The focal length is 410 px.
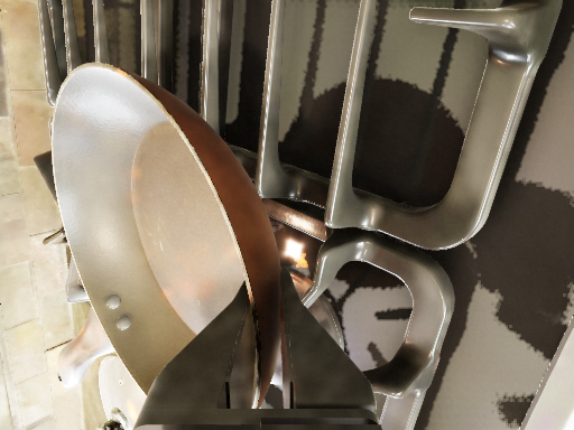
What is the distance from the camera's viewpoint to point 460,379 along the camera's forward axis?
0.241 meters

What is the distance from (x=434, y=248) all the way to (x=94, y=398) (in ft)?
2.214

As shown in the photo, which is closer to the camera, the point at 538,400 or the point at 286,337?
the point at 286,337

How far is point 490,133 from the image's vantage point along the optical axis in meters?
0.177

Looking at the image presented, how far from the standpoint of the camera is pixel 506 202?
203 millimetres

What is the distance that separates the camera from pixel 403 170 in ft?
0.770

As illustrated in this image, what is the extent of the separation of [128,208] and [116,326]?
8.3 centimetres

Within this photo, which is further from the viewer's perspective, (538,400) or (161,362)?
(161,362)

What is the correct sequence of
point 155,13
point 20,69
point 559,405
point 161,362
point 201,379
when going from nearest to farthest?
1. point 201,379
2. point 559,405
3. point 161,362
4. point 155,13
5. point 20,69

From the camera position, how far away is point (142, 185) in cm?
26.7

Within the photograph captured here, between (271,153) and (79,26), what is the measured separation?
0.335 meters

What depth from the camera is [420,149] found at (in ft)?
0.739

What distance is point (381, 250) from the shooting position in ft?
0.733

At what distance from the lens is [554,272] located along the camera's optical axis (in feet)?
0.645

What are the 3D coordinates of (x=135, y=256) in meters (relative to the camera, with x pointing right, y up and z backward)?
(-0.109, -0.030, -0.296)

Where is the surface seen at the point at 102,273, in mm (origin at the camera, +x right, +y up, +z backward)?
(-132, -42, -295)

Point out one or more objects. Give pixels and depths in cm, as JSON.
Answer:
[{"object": "frying pan", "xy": [132, 173], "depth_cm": 27.2}, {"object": "stovetop", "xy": [520, 30], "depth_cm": 14.4}]

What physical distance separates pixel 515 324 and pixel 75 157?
0.901 ft
